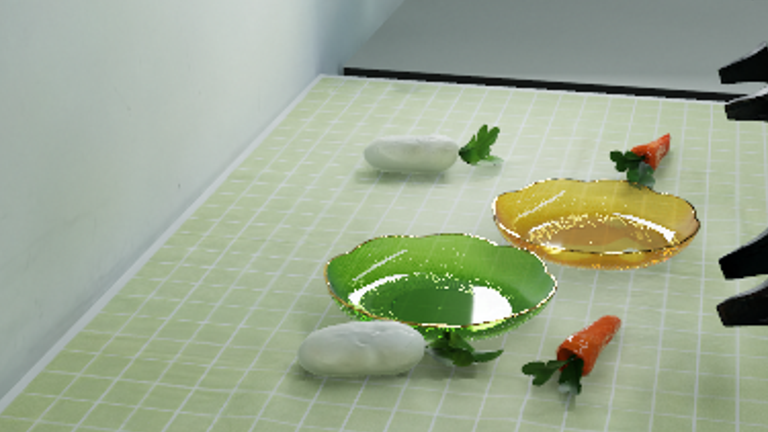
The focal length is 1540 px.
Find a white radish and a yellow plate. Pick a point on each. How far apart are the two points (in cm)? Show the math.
White radish: at (381, 158), depth ≈ 204.7 cm
Yellow plate: at (541, 207), depth ≈ 191.7 cm
Gap in the image plane ≈ 20.9 cm
Depth gap = 204.7 - 191.7 = 13.0 cm
Straight-line distance = √(gap in the image plane² + depth gap²) = √(20.9² + 13.0²) = 24.6 cm
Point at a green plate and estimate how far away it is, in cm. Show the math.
Pixel: (414, 295)
Edges: (329, 292), (556, 283)
Apparent size = √((556 - 329)² + (292 - 283)²) = 227 px
Real size ≈ 24.3 cm
Depth = focal length × real size / apparent size = 1540 × 24.3 / 227 = 164.9 cm
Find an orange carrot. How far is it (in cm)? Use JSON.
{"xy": [586, 344], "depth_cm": 150.1}
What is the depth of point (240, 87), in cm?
214.3
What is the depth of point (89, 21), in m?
1.61
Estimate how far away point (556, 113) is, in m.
2.34
